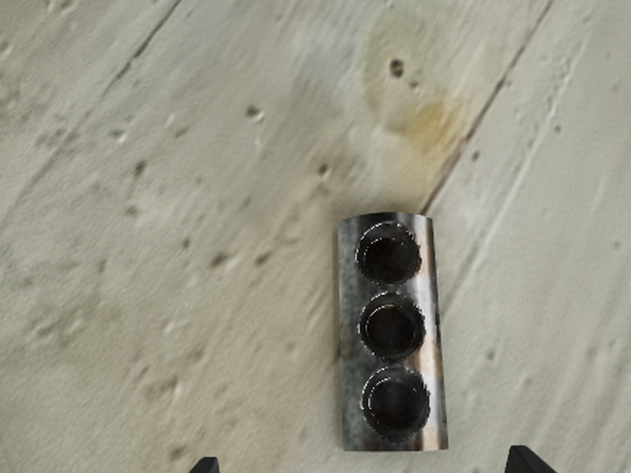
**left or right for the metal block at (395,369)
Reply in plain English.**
With the gripper as reference, the metal block at (395,369) sits to the right.

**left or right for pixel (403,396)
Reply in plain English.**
With the gripper as reference, pixel (403,396) sits to the right.

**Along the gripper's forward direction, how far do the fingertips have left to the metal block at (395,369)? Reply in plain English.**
Moving straight along its axis, the tool tip reaches the level of the metal block at (395,369) after 5.1 centimetres.

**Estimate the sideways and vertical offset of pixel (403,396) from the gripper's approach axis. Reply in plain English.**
Aligning the claw with pixel (403,396) in the gripper frame takes 1.6 centimetres to the right and 2.5 centimetres down.

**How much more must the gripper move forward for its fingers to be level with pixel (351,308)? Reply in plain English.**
Along the tool axis, pixel (351,308) sits beyond the tool tip by 6.7 centimetres.

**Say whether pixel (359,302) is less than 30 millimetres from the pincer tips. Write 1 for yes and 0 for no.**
0

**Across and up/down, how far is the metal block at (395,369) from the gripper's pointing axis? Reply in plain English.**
The in-plane displacement from the gripper axis to the metal block at (395,369) amounts to 1.3 centimetres to the right and 1.5 centimetres down.

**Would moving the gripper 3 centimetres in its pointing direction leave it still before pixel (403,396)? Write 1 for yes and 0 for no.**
1

